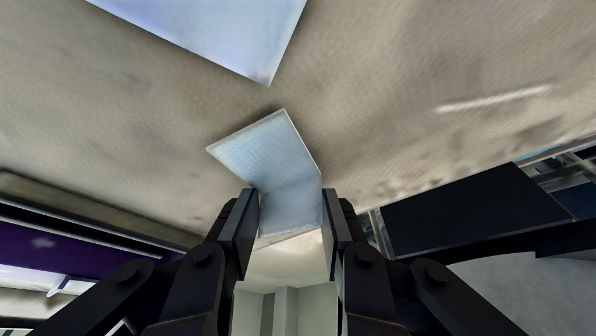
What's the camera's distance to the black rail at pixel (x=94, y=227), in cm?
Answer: 12.7
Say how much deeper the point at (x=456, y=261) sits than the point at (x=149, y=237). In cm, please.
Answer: 4.7
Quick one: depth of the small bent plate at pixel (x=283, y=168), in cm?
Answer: 9.1
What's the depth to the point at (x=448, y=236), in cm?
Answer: 19.5
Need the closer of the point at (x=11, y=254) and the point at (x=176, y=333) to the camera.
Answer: point at (x=176, y=333)
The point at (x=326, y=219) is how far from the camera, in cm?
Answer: 8.1
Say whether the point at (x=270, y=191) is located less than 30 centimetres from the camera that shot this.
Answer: yes
